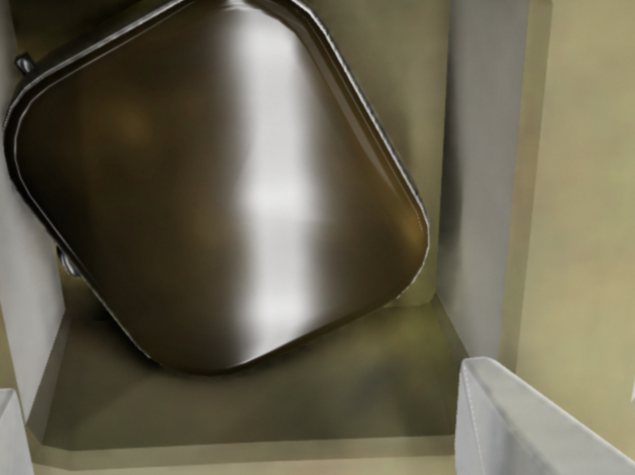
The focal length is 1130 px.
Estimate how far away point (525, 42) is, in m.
0.11
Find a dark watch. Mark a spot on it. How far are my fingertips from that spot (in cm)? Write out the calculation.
Where the fingertips would meet: at (241, 419), depth ≈ 11.7 cm
Dark watch: at (270, 221), depth ≈ 13.4 cm
Forward = object depth - fingertip depth = 13.4 - 11.7 = 1.7 cm
Right of the fingertips ≈ 0.4 cm
Down from the fingertips ≈ -2.1 cm
Total distance = √(forward² + right² + down²) = √(1.7² + 0.4² + (-2.1)²) = 2.7 cm
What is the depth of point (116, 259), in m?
0.14
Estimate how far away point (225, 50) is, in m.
0.12
